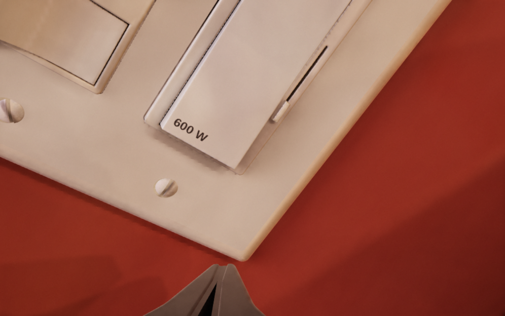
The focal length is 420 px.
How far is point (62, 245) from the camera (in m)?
0.136
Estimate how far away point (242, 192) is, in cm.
13.1
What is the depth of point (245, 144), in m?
0.119
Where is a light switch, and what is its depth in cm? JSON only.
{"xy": [277, 51], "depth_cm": 11.2}
